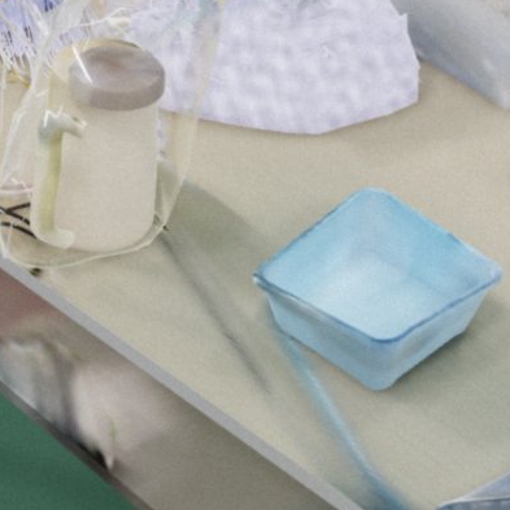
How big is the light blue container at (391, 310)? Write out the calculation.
Actual size ~ 22.0 cm
Opposite edges: (298, 235), (451, 338)
Apparent size = sqrt((451 - 298)**2 + (338 - 235)**2) = 184 px
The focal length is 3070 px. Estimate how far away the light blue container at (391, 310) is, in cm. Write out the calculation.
Depth = focal length * actual size / apparent size = 3070 * 22.0 / 184 = 367.1 cm
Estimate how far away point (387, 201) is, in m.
3.80
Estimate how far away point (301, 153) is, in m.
4.02
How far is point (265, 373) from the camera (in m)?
3.64
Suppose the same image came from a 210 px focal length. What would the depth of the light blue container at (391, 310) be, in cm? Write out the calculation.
Depth = focal length * actual size / apparent size = 210 * 22.0 / 184 = 25.1 cm
